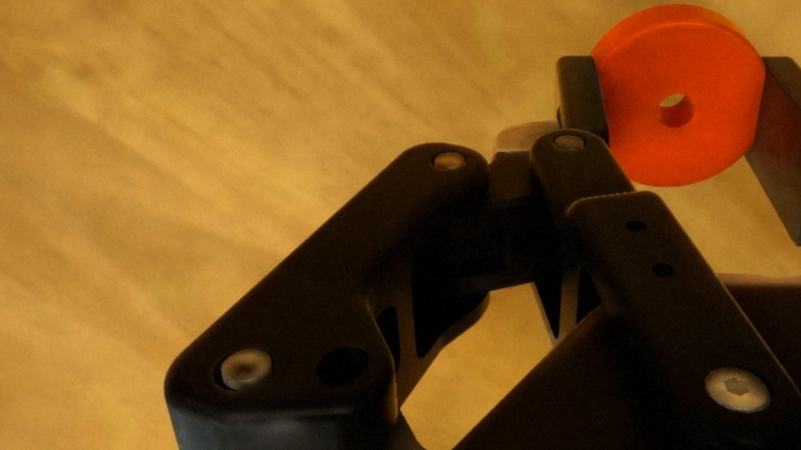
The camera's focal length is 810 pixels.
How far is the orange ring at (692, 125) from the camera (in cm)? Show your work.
True size ≈ 3.7 cm
Edge pixels: (664, 4), (703, 180)
Apparent size = √((703 - 664)² + (180 - 4)²) = 180 px
Depth = focal length × true size / apparent size = 810 × 3.7 / 180 = 16.6 cm
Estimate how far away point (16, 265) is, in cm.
28.5
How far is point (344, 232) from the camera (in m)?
0.103
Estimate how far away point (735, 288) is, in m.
0.096
